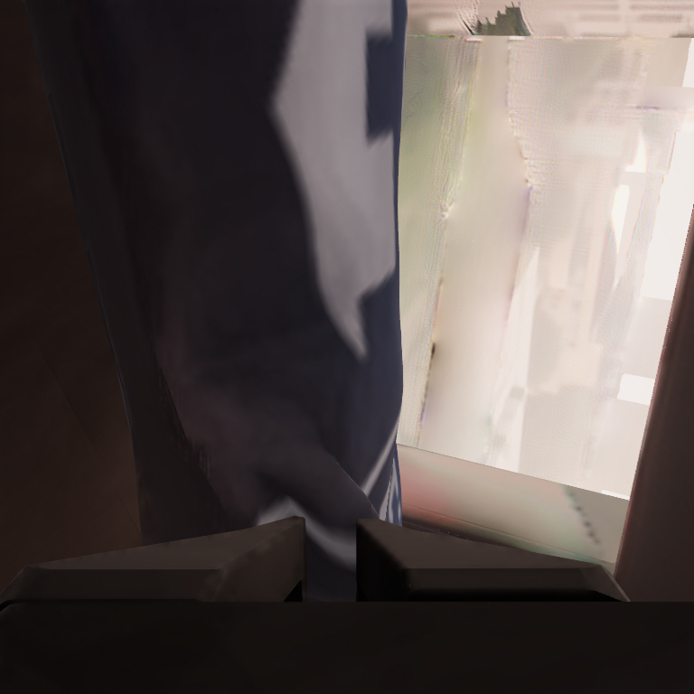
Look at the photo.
What is the distance between the camera and point (x=240, y=464)? Roughly 0.124 meters.
How much distance lies between point (x=289, y=268) and point (x=330, y=154), point to point? Roughly 0.021 meters.
What's the z-distance of point (x=289, y=268) from the camera? Roughly 0.122 meters.
Can you estimate how far point (x=41, y=8) is from point (x=241, y=488)? Roughly 0.080 meters.
Say which is nearer to the lens: point (x=41, y=8) or point (x=200, y=285). Point (x=41, y=8).
Find the depth of point (x=308, y=99). Roughly 0.106 meters.
